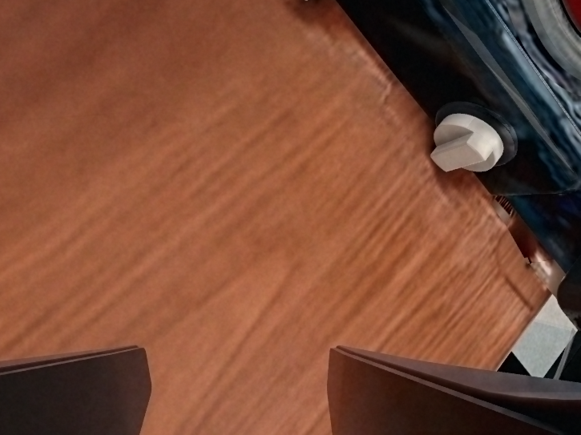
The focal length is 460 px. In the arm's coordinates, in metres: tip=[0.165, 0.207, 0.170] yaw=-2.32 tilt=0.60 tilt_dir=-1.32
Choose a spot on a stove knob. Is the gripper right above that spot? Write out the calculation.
Stove knob: pixel (455, 147)
Going straight down, the gripper lands at: (176, 293)
Gap right in the image: about 0.105 m
Gap up in the image: about 0.054 m
Image right, in the arm's axes = (cos(yaw), sin(yaw)) = (cos(-2.32), sin(-2.32)) = (-0.681, -0.732)
Image up, in the arm's axes = (-sin(yaw), cos(yaw)) = (0.732, -0.681)
Move = gap right * image right + gap up * image up = 0.105 * (-0.681, -0.732) + 0.054 * (0.732, -0.681) = (-0.032, -0.114) m
Goal = tip + move = (0.165, 0.207) + (-0.032, -0.114) = (0.133, 0.093) m
Length of the move = sqrt((-0.032)^2 + (-0.114)^2) = 0.118 m
Lined up (within 0.02 m)? 0.118 >= 0.02, so no
